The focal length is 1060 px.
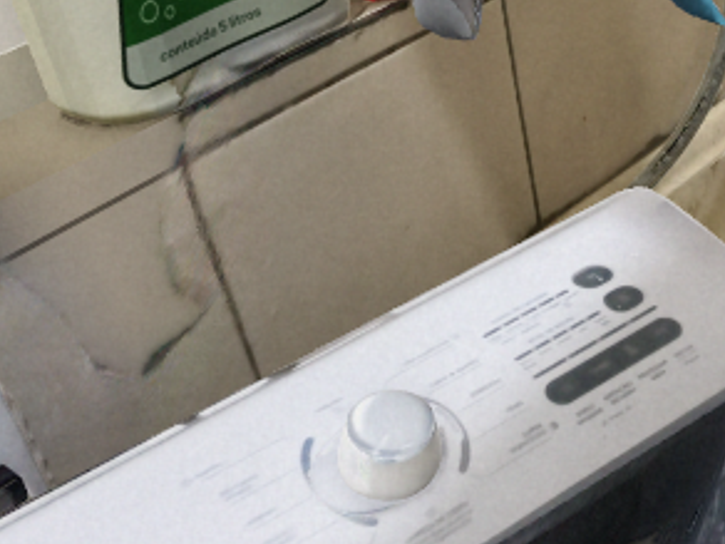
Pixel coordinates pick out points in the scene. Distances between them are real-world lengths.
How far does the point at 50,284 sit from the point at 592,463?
1.090 ft

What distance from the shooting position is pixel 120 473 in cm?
60.6

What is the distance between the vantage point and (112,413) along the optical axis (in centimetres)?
68.7

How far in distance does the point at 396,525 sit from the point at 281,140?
285 mm

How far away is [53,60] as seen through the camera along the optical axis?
662 millimetres

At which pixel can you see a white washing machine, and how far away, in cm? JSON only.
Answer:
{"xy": [542, 353], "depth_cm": 63.6}

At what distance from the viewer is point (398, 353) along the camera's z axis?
2.117 ft

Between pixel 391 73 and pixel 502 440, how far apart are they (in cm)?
30.5

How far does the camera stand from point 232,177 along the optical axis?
2.309 ft

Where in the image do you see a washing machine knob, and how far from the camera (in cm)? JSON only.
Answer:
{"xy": [378, 440], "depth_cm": 56.7}

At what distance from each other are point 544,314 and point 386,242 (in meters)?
0.190

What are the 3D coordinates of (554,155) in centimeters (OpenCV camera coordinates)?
(16.8, -10.2, 92.5)

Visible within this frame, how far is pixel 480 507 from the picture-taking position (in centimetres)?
56.9

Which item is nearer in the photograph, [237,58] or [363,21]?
[237,58]

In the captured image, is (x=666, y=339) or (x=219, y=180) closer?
(x=666, y=339)

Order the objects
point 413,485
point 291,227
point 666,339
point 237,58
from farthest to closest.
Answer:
1. point 291,227
2. point 237,58
3. point 666,339
4. point 413,485

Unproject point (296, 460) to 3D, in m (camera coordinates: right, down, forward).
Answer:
(-0.037, 0.107, 0.597)

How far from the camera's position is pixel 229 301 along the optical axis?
72.7 centimetres

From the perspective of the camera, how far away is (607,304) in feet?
2.162
